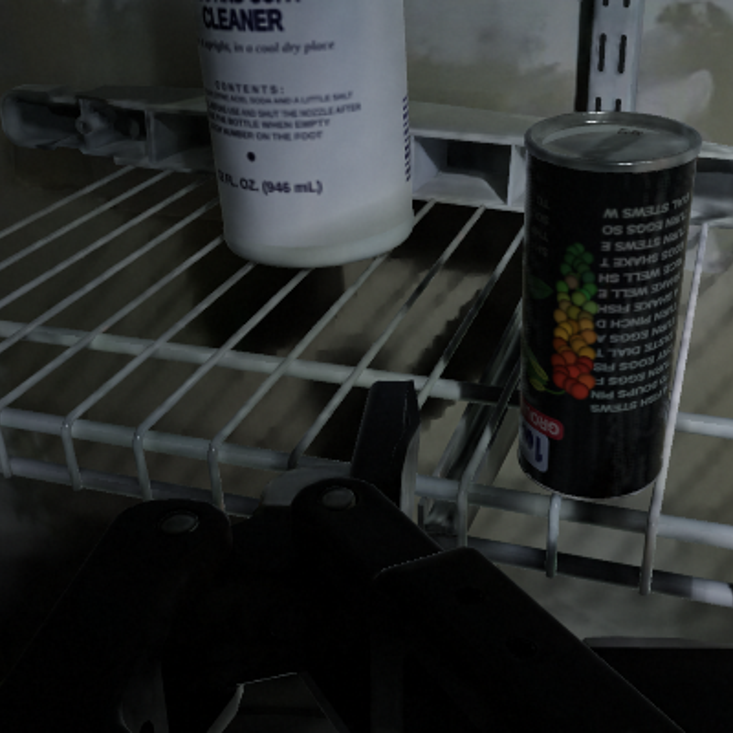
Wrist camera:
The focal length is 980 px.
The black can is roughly 38 millimetres across.
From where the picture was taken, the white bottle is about 355 millimetres away.
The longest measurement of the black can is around 98 millimetres.
